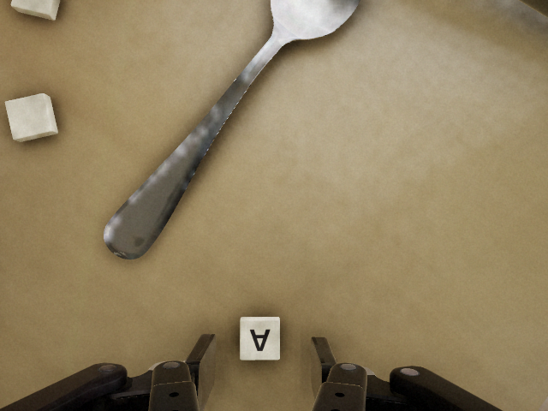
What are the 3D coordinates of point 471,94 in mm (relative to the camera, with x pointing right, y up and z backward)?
(99, 56, -183)

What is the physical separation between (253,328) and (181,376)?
6.2 centimetres

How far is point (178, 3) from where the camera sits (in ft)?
0.59

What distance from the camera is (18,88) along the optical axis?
178mm

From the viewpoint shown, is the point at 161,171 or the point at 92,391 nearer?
the point at 92,391

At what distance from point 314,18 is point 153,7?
0.262 feet

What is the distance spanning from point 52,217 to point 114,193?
3.2cm

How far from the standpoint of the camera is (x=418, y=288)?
0.18 meters

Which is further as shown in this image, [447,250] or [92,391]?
[447,250]

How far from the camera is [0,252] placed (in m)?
0.17

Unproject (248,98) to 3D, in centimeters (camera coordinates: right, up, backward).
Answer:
(-1.2, 5.3, -18.0)

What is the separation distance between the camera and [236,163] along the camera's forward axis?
17.9 cm

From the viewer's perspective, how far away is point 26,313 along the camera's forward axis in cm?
17.5

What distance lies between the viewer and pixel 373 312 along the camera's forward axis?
179mm

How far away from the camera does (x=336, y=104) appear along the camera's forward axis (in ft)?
0.59

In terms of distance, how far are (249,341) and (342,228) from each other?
7.0cm
